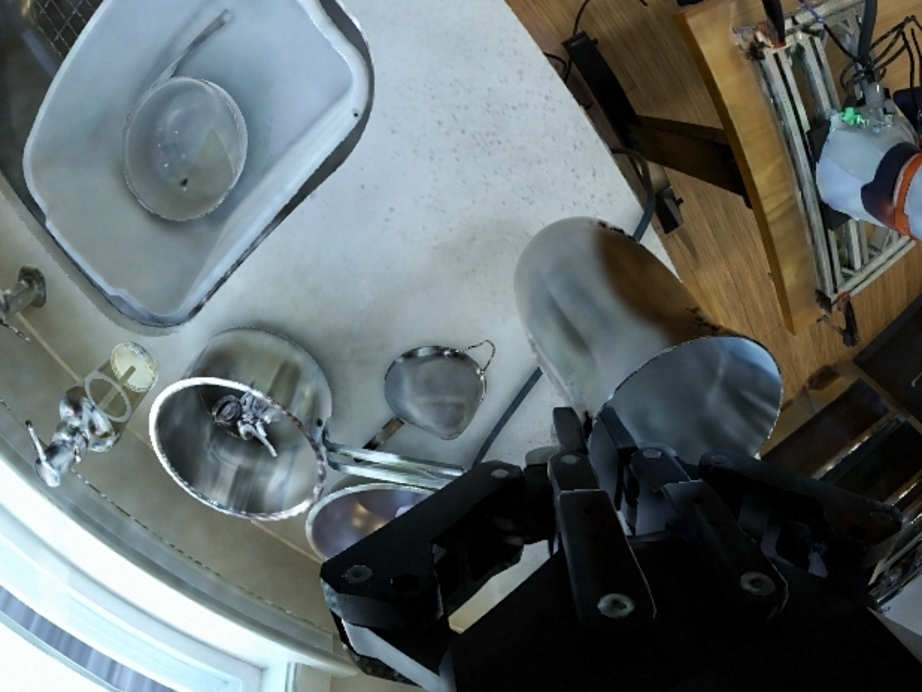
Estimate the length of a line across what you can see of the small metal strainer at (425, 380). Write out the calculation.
Physical size ≈ 8.7 cm
Edge pixels: (421, 346), (433, 435)
Size in pixels = √((433 − 421)² + (435 − 346)²) = 90 px
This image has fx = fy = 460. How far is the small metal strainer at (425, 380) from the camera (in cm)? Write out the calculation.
Distance from the camera = focal length × physical size / size in pixels = 460 × 8.7 / 90 = 44.5 cm
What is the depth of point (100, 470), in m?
0.36
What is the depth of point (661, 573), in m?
0.08
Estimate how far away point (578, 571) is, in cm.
7.1
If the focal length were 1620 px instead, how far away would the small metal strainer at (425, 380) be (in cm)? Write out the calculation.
Distance from the camera = focal length × physical size / size in pixels = 1620 × 8.7 / 90 = 156.6 cm
